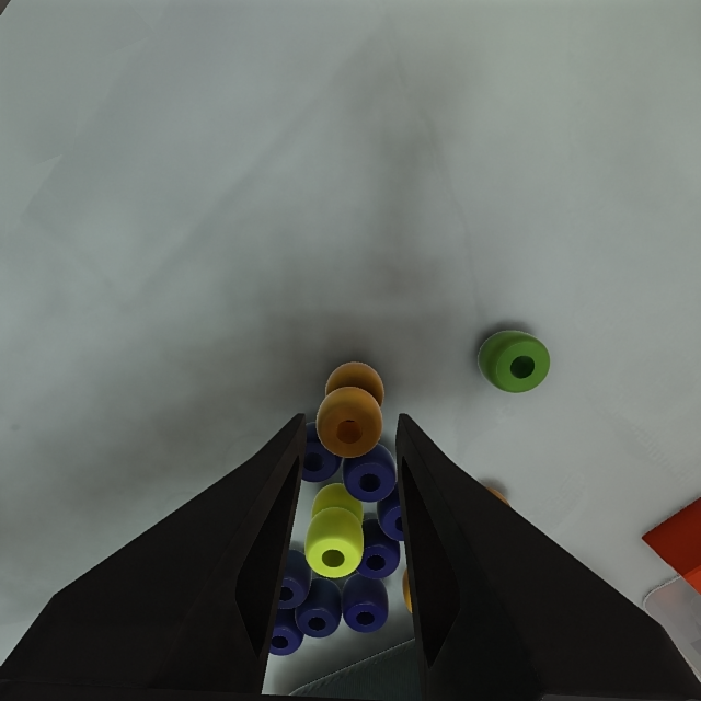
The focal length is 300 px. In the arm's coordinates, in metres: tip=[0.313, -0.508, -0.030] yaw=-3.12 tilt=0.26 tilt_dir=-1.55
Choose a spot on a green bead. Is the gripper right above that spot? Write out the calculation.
Green bead: pixel (512, 366)
Going straight down, the gripper lands at: (351, 417)
Offset right in the image: about 0.078 m
Offset up in the image: about 0.014 m
Image right, in the arm's axes = (cos(yaw), sin(yaw)) = (cos(-3.12), sin(-3.12)) = (-1.000, -0.022)
Image up, in the arm's axes = (-sin(yaw), cos(yaw)) = (0.022, -1.000)
Move = offset right * image right + offset up * image up = 0.078 * (-1.000, -0.022) + 0.014 * (0.022, -1.000) = (-0.078, -0.016) m
Goal = tip + move = (0.313, -0.508) + (-0.078, -0.016) = (0.235, -0.524) m
Length of the move = sqrt((-0.078)^2 + (-0.016)^2) = 0.080 m
Lined up (within 0.02 m)? 0.080 >= 0.02, so no
